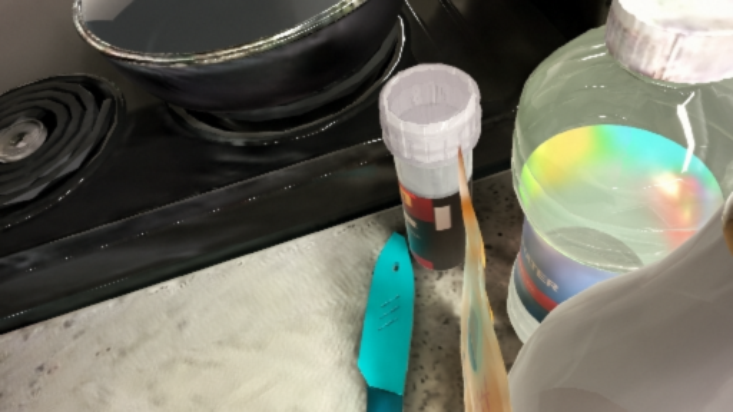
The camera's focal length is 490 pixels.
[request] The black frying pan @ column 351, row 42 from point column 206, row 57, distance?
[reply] ~95 millimeters
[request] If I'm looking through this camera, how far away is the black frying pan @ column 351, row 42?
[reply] ~332 millimeters
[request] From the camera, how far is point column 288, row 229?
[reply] ~362 millimeters
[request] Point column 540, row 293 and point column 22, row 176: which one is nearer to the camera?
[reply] Point column 540, row 293
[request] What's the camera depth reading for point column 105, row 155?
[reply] ~387 millimeters
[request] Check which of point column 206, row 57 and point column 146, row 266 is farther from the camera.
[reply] Point column 146, row 266
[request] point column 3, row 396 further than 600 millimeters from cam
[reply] Nope
